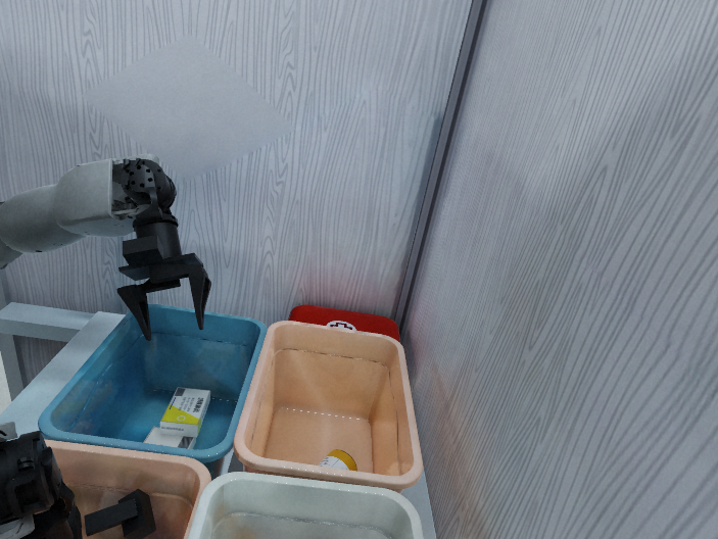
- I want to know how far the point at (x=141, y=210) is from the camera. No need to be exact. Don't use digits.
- sixty-six centimetres
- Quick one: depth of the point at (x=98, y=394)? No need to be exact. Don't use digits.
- sixty-four centimetres
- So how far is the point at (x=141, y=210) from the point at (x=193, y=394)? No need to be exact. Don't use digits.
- thirty-three centimetres
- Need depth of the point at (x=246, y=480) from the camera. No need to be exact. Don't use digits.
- forty-nine centimetres
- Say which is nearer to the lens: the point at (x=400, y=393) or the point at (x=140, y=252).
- the point at (x=140, y=252)
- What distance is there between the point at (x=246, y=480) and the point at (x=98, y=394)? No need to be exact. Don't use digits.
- twenty-nine centimetres
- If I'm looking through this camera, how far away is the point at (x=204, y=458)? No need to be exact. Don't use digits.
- fifty-one centimetres
